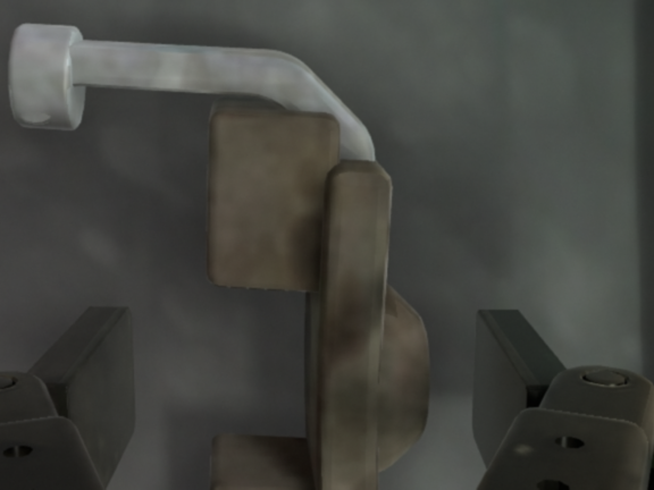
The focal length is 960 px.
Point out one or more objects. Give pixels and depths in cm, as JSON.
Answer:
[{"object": "motor bracket", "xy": [316, 185], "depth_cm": 13.4}]

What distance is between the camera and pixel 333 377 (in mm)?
137

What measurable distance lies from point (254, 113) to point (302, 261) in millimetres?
22

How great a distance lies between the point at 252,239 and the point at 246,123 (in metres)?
0.017

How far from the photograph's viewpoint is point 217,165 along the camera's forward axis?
13.3 centimetres

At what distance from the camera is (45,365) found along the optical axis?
0.122 meters

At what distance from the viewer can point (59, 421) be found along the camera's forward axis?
8.7 centimetres

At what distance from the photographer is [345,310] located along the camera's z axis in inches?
5.29

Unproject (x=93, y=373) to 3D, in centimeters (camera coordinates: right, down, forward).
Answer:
(-3.1, 1.7, 12.8)

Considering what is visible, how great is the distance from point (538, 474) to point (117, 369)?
83 mm

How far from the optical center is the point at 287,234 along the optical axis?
0.444ft

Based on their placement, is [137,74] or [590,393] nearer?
[590,393]

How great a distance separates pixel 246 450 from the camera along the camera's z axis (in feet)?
0.510

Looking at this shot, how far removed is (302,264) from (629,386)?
1.95 inches

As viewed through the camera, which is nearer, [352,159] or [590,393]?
[590,393]

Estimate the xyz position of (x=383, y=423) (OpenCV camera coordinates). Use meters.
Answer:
(0.008, 0.026, 0.139)

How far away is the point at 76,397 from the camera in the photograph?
0.119 metres
